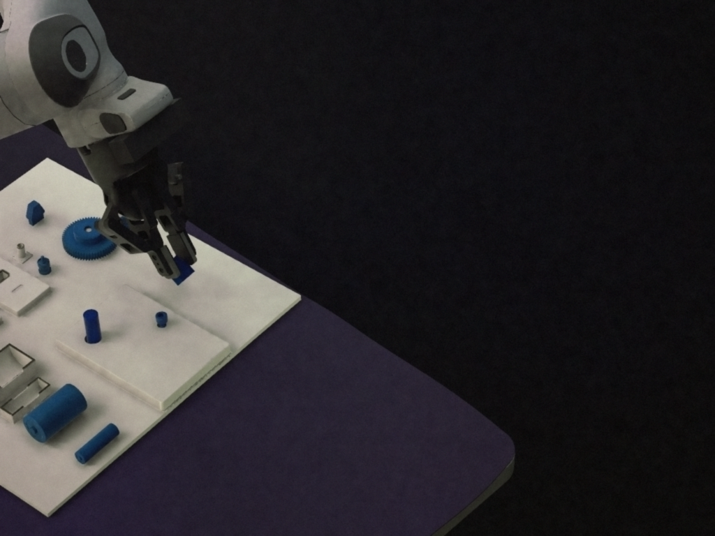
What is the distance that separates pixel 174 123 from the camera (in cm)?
190.5

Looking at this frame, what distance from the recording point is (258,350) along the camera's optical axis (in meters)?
1.97

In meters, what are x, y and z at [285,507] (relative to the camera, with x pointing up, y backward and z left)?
(-0.232, -1.811, 0.069)

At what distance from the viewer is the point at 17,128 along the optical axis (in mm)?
1829

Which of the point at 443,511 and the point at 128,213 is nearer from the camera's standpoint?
the point at 443,511

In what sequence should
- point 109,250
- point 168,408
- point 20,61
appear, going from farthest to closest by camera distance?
1. point 109,250
2. point 168,408
3. point 20,61

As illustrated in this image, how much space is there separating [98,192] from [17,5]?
0.36 meters

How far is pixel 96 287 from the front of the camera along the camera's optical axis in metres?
2.03

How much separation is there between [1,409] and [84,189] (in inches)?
14.04

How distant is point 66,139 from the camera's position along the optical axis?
192.0 cm

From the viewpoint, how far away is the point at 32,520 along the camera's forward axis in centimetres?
180.2

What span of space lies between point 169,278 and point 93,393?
157 millimetres

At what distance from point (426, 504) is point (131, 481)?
29.1cm

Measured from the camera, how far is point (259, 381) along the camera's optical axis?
1934mm

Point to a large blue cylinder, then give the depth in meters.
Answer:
[56,419], 1.855 meters

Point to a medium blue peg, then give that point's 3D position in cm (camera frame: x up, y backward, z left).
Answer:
[92, 316], at (-5.0, -192.8, 27.3)

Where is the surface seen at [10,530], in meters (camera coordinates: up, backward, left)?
(-0.251, -1.794, 0.332)

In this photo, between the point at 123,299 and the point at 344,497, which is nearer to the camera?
the point at 344,497

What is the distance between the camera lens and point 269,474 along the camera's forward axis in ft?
6.04
